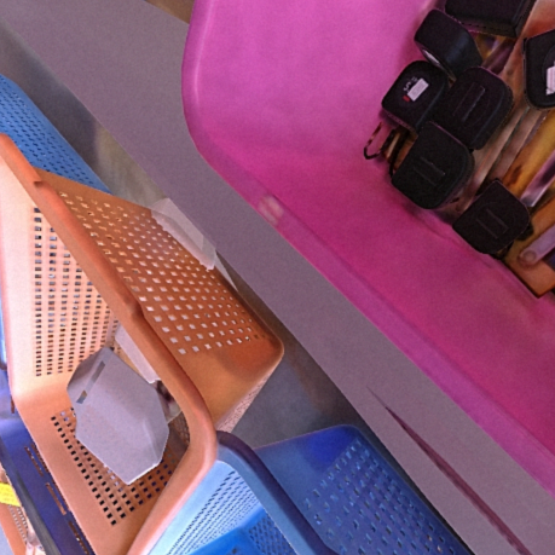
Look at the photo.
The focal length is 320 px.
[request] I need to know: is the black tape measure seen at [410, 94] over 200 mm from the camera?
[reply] yep
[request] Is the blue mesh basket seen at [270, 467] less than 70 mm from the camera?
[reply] nope
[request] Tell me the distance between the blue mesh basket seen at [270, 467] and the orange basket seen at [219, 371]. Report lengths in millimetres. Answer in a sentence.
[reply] They're about 65 mm apart.
